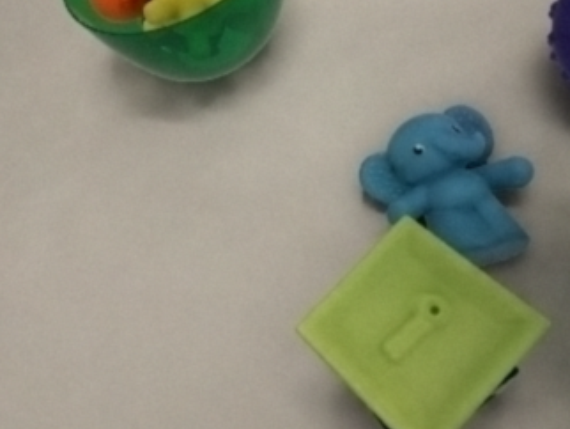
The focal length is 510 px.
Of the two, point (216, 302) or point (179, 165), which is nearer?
point (216, 302)

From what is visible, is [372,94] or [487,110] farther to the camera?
[372,94]

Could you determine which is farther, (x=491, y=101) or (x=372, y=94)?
(x=372, y=94)

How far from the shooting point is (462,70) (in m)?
0.317

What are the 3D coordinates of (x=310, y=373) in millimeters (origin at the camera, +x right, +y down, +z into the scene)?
(13, 82, 262)

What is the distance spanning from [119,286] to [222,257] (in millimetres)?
69

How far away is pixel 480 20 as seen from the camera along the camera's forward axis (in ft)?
1.082

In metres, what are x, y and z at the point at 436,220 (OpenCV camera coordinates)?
(0.076, 0.003, 0.257)

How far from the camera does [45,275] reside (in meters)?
0.331

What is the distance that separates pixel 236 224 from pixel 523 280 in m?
0.160

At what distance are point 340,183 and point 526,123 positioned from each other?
0.357ft

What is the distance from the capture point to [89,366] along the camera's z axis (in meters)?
0.295

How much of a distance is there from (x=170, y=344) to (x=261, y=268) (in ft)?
0.221

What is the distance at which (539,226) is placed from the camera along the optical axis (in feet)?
0.870

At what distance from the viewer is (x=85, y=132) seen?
378mm

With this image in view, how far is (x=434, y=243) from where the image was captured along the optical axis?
164 millimetres

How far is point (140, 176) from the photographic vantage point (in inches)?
13.62
